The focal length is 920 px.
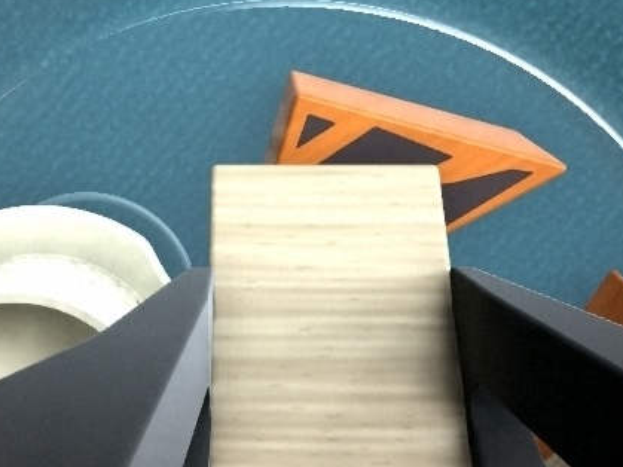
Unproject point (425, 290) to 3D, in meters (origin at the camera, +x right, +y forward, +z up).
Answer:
(0.013, 0.105, -0.006)

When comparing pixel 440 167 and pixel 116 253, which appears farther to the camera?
pixel 116 253

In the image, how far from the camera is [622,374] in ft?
0.206

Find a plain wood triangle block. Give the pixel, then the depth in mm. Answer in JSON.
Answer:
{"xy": [348, 252], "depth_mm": 106}

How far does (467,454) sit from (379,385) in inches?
0.44

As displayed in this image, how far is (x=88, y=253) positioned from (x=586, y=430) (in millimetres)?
112

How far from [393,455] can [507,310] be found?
0.073 ft

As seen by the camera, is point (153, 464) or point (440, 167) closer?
point (153, 464)

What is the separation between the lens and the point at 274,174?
11.0 centimetres

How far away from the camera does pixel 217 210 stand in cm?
10.8

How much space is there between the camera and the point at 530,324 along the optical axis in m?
0.079

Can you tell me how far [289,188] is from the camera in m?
0.110

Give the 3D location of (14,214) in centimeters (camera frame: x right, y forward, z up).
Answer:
(-5.3, 16.0, 0.3)

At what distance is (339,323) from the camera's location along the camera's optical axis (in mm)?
102

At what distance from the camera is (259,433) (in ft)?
0.316

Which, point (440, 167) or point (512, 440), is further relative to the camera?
point (440, 167)

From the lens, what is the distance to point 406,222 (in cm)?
10.9
